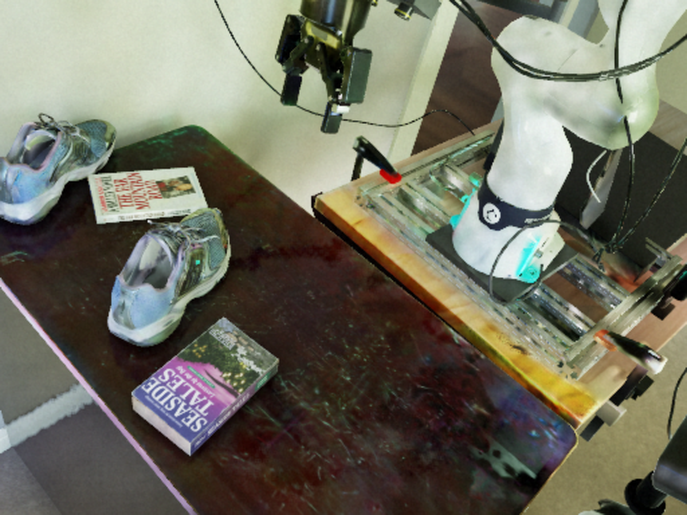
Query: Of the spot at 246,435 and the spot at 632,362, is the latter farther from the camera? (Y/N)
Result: Y
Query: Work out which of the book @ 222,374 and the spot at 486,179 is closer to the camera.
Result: the book @ 222,374
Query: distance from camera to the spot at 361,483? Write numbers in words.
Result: eight hundred thirty-two millimetres
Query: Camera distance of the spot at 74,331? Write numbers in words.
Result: nine hundred seven millimetres
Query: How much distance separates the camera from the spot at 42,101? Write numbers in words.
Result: one thousand one hundred five millimetres
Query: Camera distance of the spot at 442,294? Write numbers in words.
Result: one thousand one hundred twenty-four millimetres
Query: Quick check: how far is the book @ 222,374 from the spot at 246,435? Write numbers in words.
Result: eighty-four millimetres
